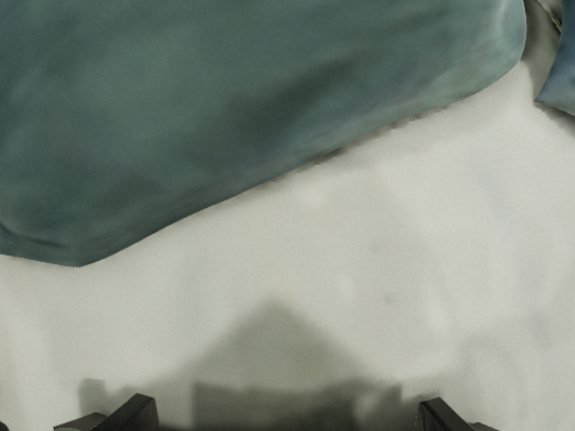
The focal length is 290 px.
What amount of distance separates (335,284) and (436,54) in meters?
0.088

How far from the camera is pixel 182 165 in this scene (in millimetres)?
79

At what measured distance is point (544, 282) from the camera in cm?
10.1

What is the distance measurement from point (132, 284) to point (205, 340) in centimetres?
3.8

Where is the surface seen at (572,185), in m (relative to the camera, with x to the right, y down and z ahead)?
(0.179, -0.018, 0.116)

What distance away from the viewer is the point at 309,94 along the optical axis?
0.069 m

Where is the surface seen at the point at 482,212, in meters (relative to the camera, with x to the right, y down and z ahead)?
(0.093, -0.001, 0.115)

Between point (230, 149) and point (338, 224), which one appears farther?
point (338, 224)

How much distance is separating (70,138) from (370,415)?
0.456 ft

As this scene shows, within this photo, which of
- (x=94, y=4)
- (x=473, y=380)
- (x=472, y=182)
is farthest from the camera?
(x=472, y=182)

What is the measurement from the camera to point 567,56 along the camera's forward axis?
0.097m

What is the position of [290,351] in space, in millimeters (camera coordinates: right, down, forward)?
(1, 50, 97)

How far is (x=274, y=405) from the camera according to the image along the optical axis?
9.2 cm

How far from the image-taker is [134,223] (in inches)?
3.85

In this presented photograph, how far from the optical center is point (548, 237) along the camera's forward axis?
107mm

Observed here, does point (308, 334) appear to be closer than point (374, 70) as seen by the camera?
No

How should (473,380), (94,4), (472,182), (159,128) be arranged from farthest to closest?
(472,182)
(473,380)
(159,128)
(94,4)

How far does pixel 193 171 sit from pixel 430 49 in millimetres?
79

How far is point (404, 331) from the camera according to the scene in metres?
0.101

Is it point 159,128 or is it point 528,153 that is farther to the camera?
point 528,153

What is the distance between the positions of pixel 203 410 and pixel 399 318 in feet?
0.282

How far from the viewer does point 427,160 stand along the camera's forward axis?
12.1 centimetres

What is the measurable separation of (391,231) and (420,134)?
1.90 inches
